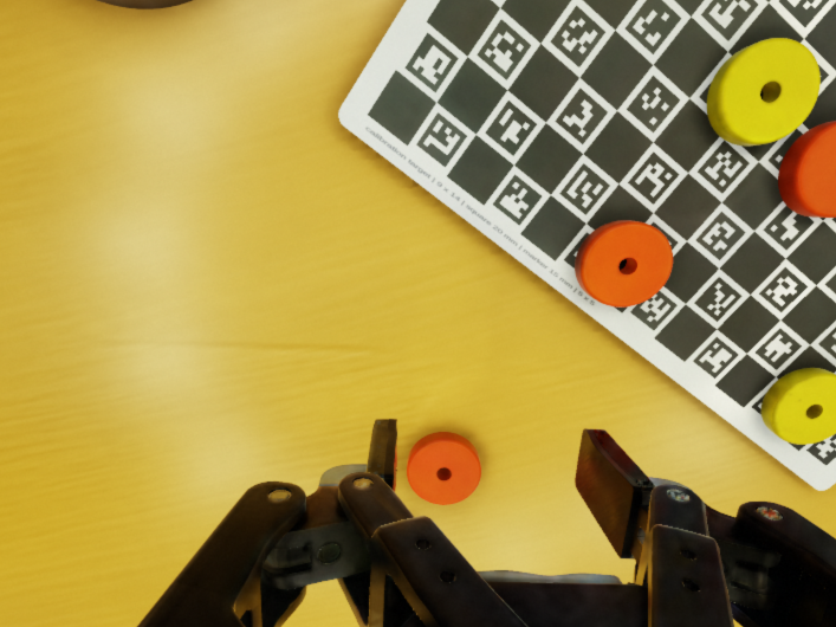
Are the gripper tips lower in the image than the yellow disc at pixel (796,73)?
Yes.
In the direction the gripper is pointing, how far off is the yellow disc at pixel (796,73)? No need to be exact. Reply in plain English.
Counting only the direction the gripper points, the yellow disc at pixel (796,73) is ahead of the jaw tips by 5 cm.
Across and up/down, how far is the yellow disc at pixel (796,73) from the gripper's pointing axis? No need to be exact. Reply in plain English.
The sideways and vertical offset from the gripper's axis to the yellow disc at pixel (796,73) is 12 cm to the right and 13 cm up.
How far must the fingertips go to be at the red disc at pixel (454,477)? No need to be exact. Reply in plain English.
From the end effector fingertips to the red disc at pixel (454,477) it is 8 cm.
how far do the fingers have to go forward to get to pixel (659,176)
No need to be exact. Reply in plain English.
For the fingertips to be even with pixel (659,176), the arm must advance 6 cm.
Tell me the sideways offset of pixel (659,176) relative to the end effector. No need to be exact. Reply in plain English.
To line the gripper up with pixel (659,176), it needs to move 8 cm to the right.
